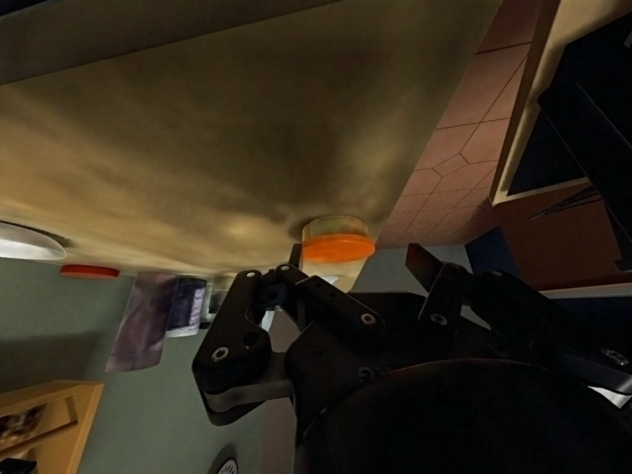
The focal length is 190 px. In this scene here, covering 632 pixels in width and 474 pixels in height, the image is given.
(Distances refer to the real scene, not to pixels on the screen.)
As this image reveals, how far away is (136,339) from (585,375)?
1.745 ft

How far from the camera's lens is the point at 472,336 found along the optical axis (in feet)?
0.22

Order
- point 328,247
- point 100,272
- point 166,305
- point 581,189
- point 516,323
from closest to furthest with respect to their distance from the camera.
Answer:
point 516,323
point 328,247
point 100,272
point 166,305
point 581,189

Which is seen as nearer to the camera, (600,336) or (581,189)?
(600,336)

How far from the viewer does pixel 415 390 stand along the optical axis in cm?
3.2

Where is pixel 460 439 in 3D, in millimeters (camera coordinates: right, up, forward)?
(19, -27, 25)

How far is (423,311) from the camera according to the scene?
0.07 meters

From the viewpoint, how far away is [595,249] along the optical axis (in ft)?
3.34

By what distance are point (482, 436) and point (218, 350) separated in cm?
6.5

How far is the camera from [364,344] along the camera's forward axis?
65mm

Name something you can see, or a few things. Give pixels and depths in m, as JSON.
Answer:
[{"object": "small white dish", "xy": [24, 242], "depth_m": 0.174}, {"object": "red lid", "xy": [65, 270], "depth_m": 0.323}, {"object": "purple cup", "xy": [139, 354], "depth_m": 0.346}]

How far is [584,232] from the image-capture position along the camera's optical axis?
1.06 m

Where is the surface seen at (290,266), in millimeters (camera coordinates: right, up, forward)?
(-15, -17, 109)

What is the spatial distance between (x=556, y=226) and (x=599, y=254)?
10.02 inches

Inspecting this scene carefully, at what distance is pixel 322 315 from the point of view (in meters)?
0.08

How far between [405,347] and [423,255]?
3.29 inches

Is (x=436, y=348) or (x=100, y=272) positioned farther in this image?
(x=100, y=272)

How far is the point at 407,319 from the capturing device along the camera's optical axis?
0.249 ft
